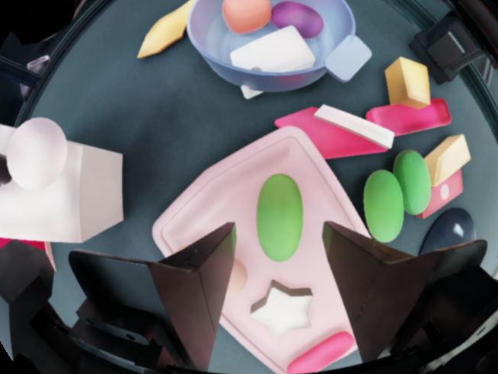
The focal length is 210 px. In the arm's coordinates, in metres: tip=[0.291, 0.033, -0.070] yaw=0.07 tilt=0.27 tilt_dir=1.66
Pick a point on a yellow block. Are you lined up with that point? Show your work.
Yellow block: at (443, 157)
Spot straight below the gripper: (277, 223)
Error right in the image ≈ 0.157 m
Error up in the image ≈ 0.052 m
Image right, in the arm's axes = (cos(yaw), sin(yaw)) = (cos(0.07), sin(0.07)) = (0.998, 0.070)
Image up, in the arm's axes = (-sin(yaw), cos(yaw)) = (-0.070, 0.998)
Move = error right * image right + error up * image up = 0.157 * (0.998, 0.070) + 0.052 * (-0.070, 0.998) = (0.153, 0.063) m
Goal = tip + move = (0.291, 0.033) + (0.153, 0.063) = (0.444, 0.096) m
Distance to move = sqrt(0.153^2 + 0.063^2) = 0.165 m
Lined up (within 0.02 m)? 0.165 >= 0.02, so no
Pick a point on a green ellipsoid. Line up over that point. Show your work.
Green ellipsoid: at (270, 217)
Spot straight below the gripper: (277, 223)
Error right in the image ≈ -0.005 m
Error up in the image ≈ 0.003 m
Image right, in the arm's axes = (cos(yaw), sin(yaw)) = (cos(0.07), sin(0.07)) = (0.998, 0.070)
Image up, in the arm's axes = (-sin(yaw), cos(yaw)) = (-0.070, 0.998)
Move = error right * image right + error up * image up = -0.005 * (0.998, 0.070) + 0.003 * (-0.070, 0.998) = (-0.005, 0.003) m
Goal = tip + move = (0.291, 0.033) + (-0.005, 0.003) = (0.286, 0.036) m
Distance to move = sqrt((-0.005)^2 + 0.003^2) = 0.006 m
Already lined up (within 0.02 m)? 0.006 < 0.02, so yes
